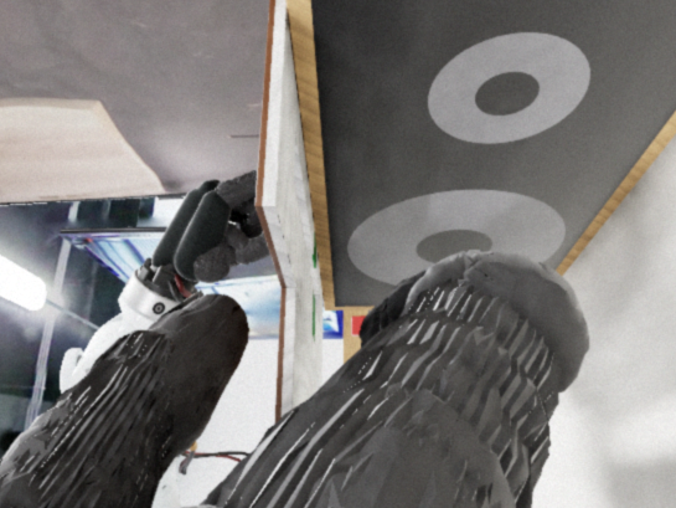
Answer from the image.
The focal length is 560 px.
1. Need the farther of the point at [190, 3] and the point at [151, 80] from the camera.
The point at [151, 80]
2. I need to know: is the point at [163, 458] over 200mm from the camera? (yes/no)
No
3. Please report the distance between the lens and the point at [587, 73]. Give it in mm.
101mm
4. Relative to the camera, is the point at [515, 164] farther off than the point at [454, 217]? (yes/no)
No
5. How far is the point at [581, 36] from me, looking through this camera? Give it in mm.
94mm
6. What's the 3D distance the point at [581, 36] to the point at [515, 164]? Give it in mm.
37mm
